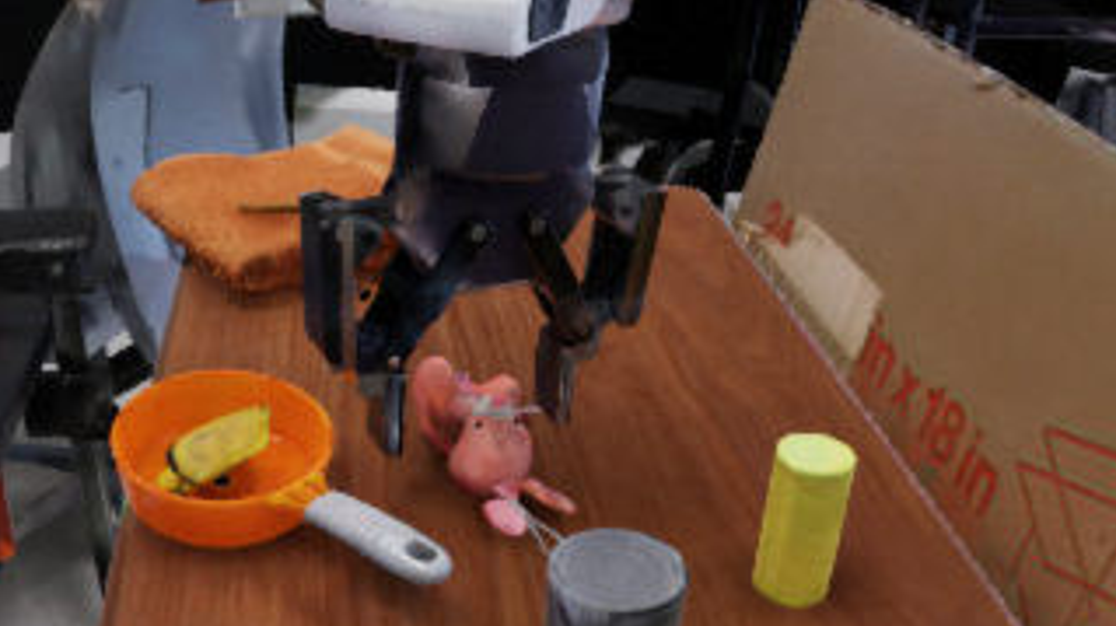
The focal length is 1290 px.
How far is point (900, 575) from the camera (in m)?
0.51
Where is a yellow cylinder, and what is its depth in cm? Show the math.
Position in the image: (813, 515)
Edge pixels: (786, 604), (820, 433)
Size in the image = √((820 − 786)² + (604 − 433)²) = 174 px
True size ≈ 6.6 cm
Distance from the camera = focal length × true size / size in the image = 1290 × 6.6 / 174 = 48.9 cm
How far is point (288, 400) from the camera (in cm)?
52.2
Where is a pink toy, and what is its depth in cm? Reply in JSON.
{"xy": [449, 403], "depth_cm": 52.9}
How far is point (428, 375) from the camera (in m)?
0.53
